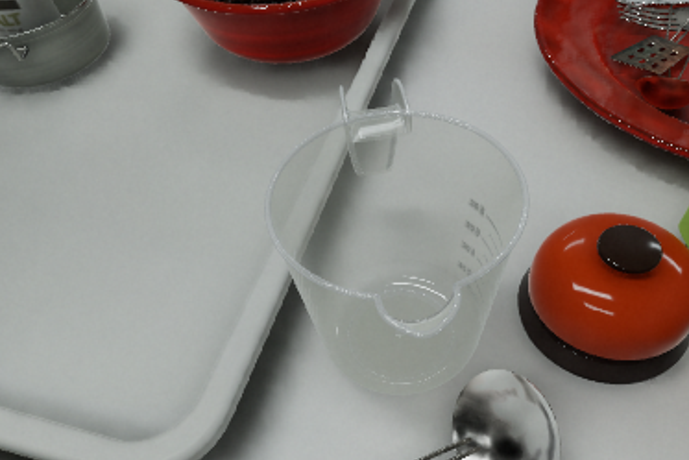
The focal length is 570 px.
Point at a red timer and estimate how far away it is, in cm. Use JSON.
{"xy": [580, 307], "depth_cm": 21.2}
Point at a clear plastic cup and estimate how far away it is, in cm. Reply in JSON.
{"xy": [392, 274], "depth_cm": 26.3}
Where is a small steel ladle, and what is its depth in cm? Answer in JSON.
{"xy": [523, 431], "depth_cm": 20.4}
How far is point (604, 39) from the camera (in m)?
0.36
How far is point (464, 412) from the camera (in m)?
0.21
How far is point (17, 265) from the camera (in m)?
0.28
